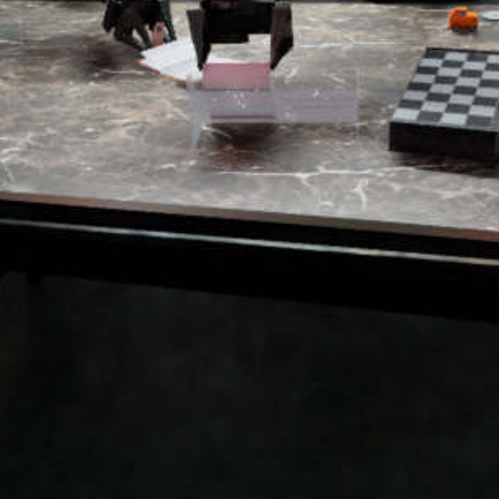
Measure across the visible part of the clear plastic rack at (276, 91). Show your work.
Real span ≈ 20.4 cm
Opposite edges: (189, 110), (357, 110)
Apparent span = 357 - 189 = 168 px
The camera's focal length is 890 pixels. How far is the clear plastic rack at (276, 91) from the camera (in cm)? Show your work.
Distance from the camera = focal length * real span / apparent span = 890 * 20.4 / 168 = 108.1 cm
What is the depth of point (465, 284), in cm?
87.4
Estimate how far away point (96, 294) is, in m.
2.143
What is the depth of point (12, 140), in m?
1.168
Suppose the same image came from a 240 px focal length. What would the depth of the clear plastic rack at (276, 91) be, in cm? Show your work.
Distance from the camera = focal length * real span / apparent span = 240 * 20.4 / 168 = 29.1 cm
